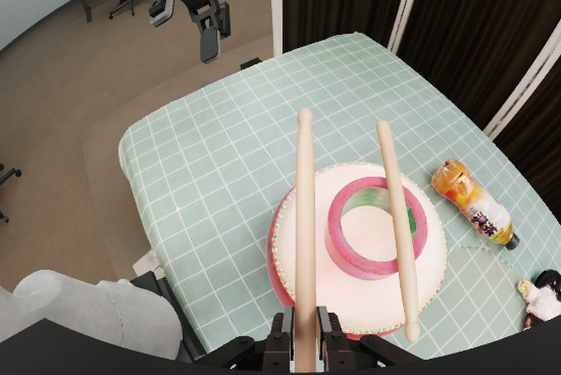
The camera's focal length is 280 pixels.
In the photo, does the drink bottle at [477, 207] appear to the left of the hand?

No

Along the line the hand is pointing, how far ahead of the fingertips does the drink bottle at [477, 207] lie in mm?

234 millimeters

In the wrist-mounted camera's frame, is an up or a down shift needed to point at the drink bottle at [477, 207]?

Up

